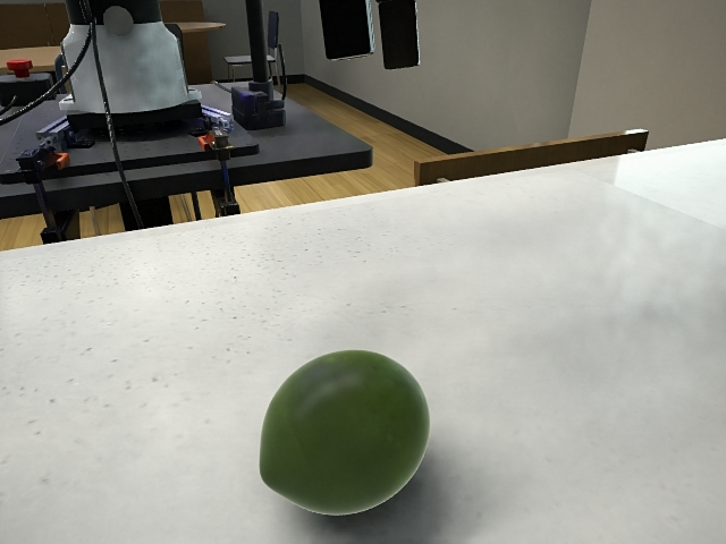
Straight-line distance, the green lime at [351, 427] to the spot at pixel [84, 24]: 0.692 meters.
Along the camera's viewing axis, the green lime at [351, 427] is 0.179 meters out.
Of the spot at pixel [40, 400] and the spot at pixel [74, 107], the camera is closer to the spot at pixel [40, 400].
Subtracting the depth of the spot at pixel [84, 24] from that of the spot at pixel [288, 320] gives -0.338 meters.
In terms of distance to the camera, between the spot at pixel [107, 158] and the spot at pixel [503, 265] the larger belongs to the spot at pixel [107, 158].
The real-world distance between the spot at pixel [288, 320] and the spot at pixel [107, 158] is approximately 0.455 meters.
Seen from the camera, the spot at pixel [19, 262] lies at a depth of 0.395 meters.
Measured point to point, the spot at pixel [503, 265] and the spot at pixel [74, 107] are 0.626 meters apart.
